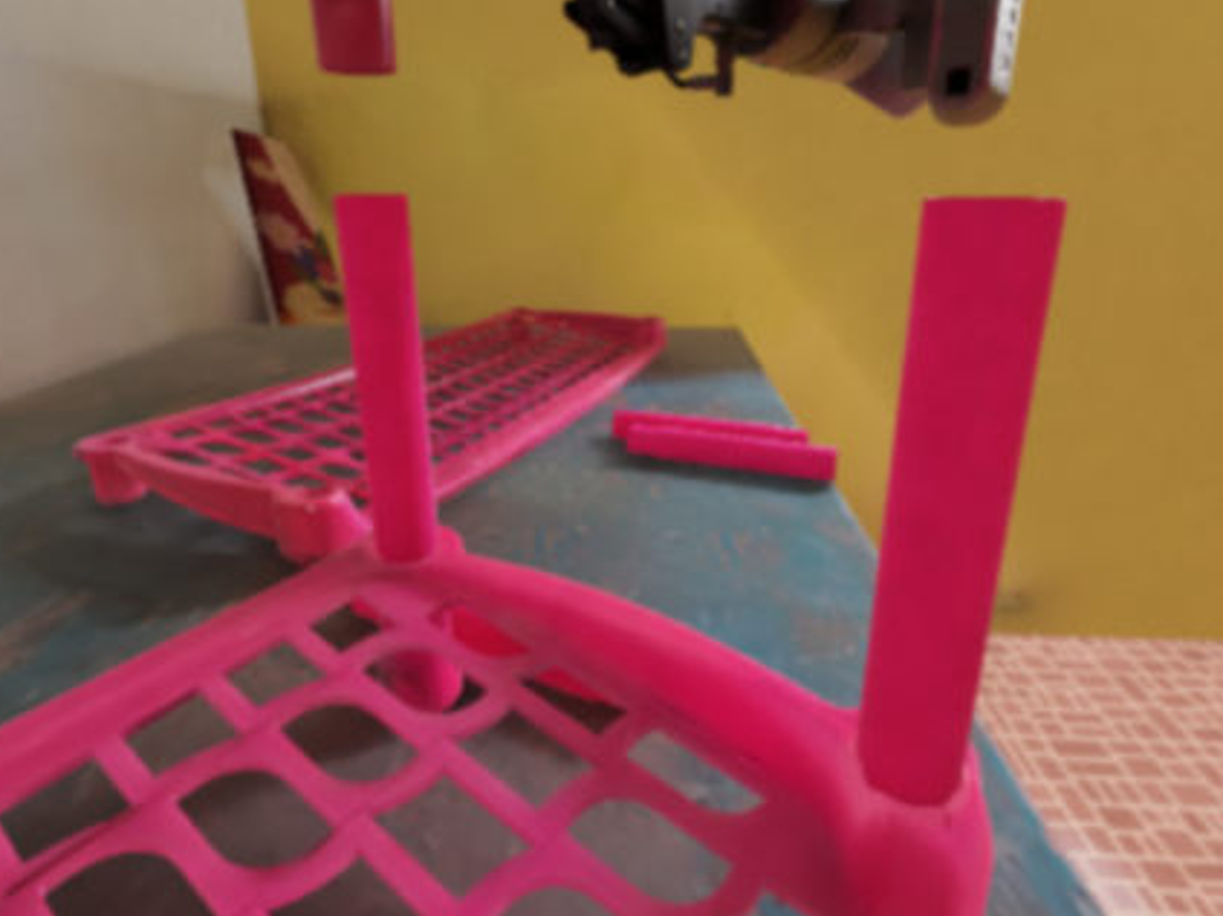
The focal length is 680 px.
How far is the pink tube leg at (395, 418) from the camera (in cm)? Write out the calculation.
Actual size ≈ 14.5 cm
Edges: (369, 193), (412, 563)
Apparent size = sqrt((412 - 369)^2 + (563 - 193)^2) = 372 px
Depth = focal length * actual size / apparent size = 680 * 14.5 / 372 = 26.5 cm
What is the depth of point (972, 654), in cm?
15.6
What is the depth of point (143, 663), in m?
0.226
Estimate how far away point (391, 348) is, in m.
0.253
